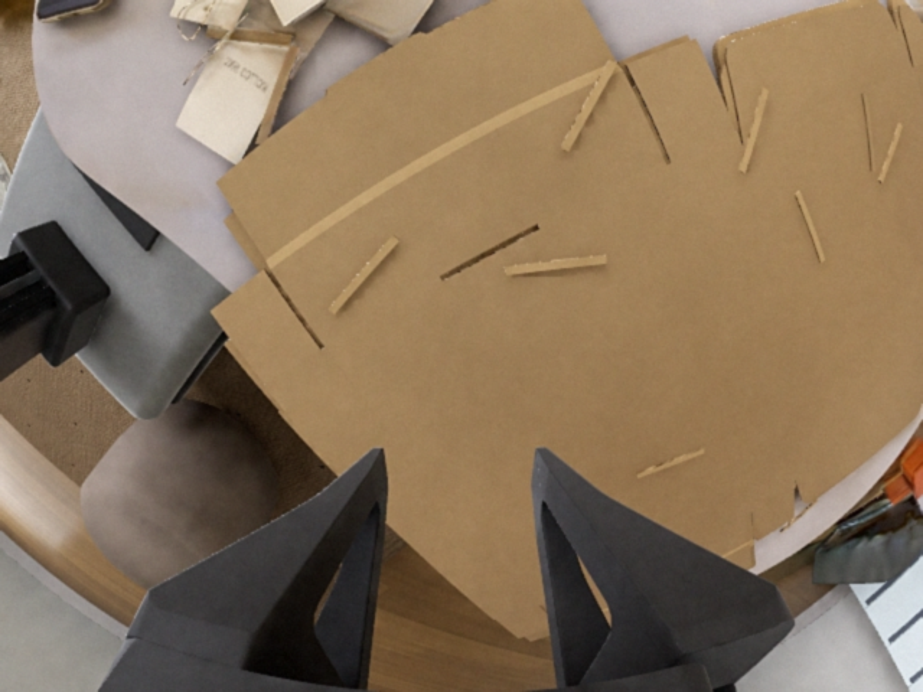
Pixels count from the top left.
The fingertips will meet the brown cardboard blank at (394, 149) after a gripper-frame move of 1.1 inches left, 3.2 inches up and 4.5 inches forward.
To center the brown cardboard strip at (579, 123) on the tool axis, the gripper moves 2.2 inches right and 3.7 inches up.
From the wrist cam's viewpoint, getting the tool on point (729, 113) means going up.
